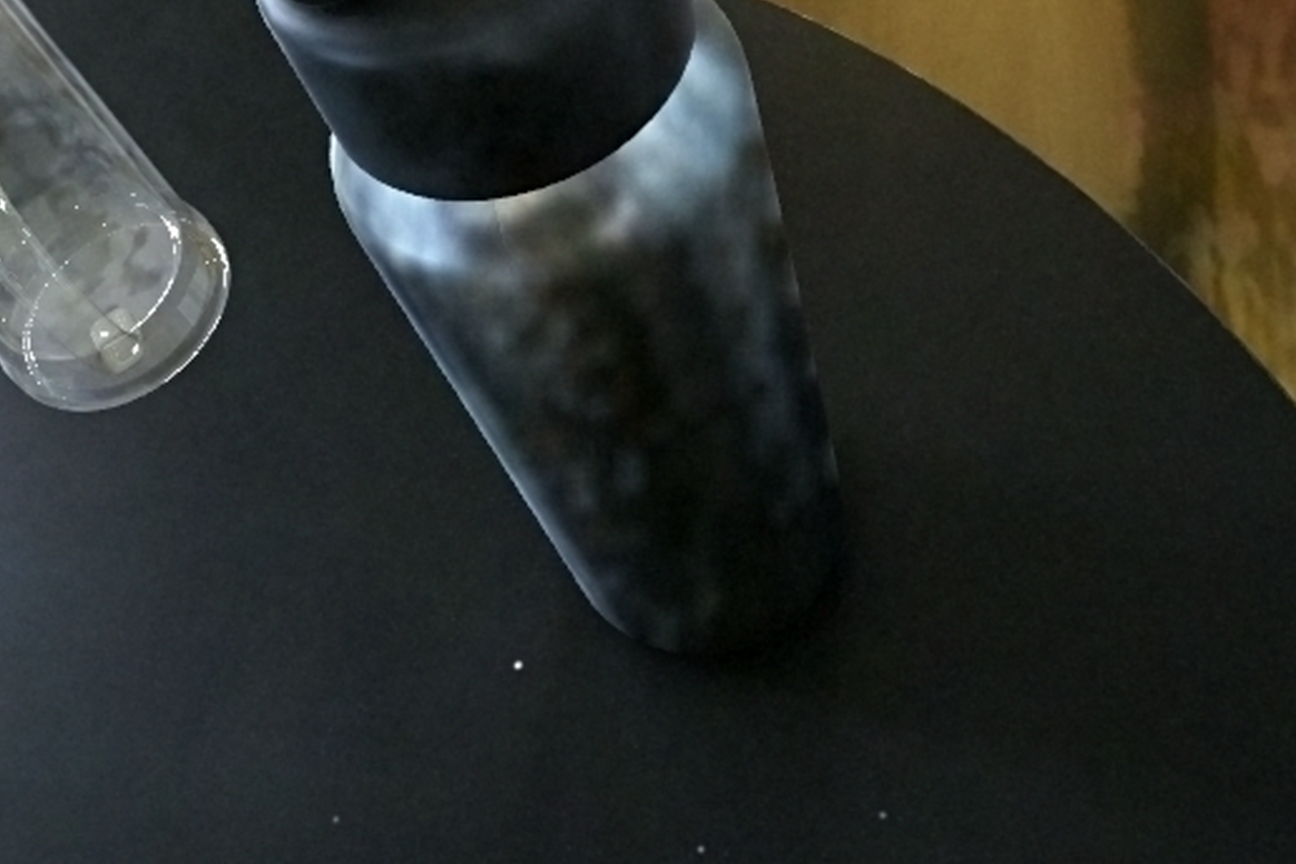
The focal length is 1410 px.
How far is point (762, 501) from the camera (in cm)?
35.2
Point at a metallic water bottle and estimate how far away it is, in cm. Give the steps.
Position in the image: (661, 480)
Opposite edges: (472, 419), (796, 281)
Span in pixels = sqrt((796 - 472)**2 + (419 - 281)**2) = 352 px
True span ~ 7.9 cm
Distance = focal length * true span / span in pixels = 1410 * 7.9 / 352 = 31.6 cm
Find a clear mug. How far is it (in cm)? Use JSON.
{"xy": [26, 144], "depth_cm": 44.0}
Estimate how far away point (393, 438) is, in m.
0.492
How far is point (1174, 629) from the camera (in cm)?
39.2
